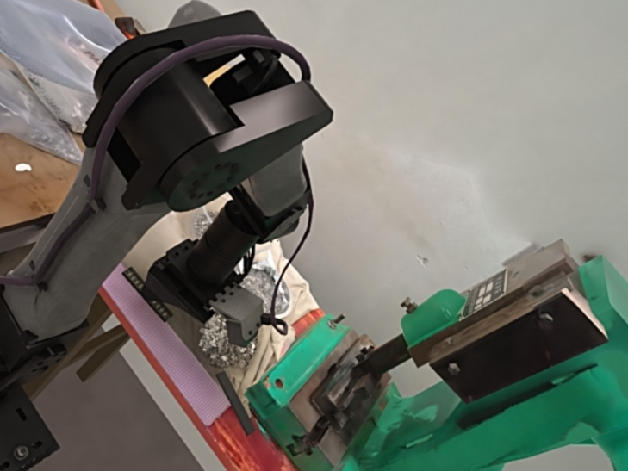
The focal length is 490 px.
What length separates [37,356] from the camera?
0.406 m

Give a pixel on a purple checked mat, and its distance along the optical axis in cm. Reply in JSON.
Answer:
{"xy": [127, 300], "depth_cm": 66.1}

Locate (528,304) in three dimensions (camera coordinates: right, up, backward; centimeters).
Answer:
(22.6, -7.4, -55.0)

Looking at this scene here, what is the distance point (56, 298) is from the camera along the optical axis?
1.188 ft

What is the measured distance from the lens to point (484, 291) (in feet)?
2.218

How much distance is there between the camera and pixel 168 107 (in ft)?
0.891

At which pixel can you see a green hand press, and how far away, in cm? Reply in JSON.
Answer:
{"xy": [535, 329], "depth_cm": 53.1}

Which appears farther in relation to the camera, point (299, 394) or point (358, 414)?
point (358, 414)

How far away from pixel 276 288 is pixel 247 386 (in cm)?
22.8

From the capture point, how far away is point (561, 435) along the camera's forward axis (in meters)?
0.586

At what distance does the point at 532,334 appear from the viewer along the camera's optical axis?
0.534m

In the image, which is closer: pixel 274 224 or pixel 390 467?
pixel 274 224

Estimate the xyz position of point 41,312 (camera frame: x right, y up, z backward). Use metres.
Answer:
(-0.217, -0.062, -0.371)

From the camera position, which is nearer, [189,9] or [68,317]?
[68,317]

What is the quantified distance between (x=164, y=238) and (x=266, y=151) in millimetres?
525

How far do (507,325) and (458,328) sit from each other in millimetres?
95

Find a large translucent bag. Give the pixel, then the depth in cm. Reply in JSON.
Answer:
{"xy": [65, 54], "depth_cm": 71.1}

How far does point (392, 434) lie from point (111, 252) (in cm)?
55.7

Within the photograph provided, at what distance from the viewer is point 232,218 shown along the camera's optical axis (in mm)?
561

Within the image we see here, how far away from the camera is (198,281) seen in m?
0.608
